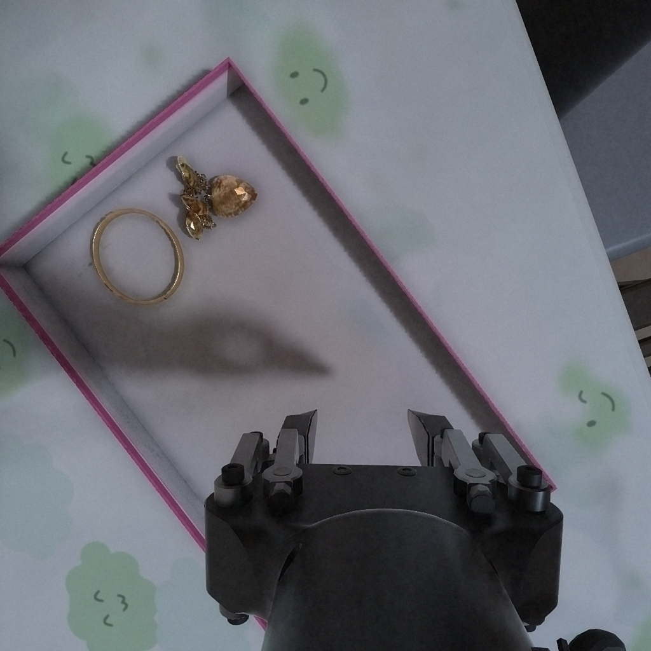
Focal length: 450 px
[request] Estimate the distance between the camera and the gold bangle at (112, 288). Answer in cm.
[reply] 29.0
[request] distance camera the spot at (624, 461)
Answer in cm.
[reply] 28.7
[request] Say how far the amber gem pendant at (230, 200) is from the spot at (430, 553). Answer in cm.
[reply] 24.5
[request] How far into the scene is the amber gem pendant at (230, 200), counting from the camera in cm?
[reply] 27.8
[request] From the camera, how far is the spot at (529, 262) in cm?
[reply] 28.5
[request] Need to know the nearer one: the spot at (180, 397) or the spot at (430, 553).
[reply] spot at (430, 553)
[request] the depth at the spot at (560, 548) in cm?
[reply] 11.2
